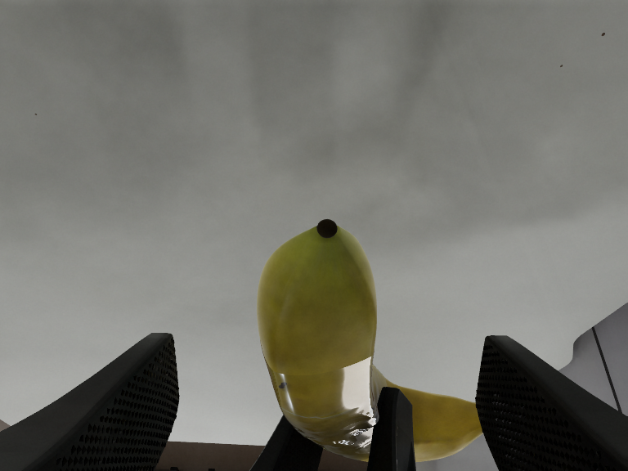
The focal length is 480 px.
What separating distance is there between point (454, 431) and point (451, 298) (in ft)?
0.409

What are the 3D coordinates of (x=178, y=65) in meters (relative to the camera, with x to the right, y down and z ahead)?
(-0.051, -0.064, 0.179)

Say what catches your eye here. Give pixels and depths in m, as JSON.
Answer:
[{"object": "yellow banana", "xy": [329, 396], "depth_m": 0.139}]

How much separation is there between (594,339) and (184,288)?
0.331 m

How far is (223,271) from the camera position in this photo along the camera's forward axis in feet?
0.990

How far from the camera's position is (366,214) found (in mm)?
251

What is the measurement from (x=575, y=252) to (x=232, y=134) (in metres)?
0.206

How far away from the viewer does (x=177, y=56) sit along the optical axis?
0.176 m

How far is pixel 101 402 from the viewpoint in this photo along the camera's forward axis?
8.5cm

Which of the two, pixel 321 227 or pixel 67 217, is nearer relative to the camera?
pixel 321 227

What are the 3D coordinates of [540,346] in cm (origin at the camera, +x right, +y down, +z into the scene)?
(18.4, 9.0, 38.9)

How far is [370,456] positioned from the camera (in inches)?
6.43

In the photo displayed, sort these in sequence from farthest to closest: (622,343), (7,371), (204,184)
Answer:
(7,371), (622,343), (204,184)

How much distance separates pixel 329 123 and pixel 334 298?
11.5 cm

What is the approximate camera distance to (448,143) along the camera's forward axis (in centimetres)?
20.9

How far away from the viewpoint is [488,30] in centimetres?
16.5

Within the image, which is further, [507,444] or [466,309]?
[466,309]

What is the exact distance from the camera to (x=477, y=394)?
12.2cm
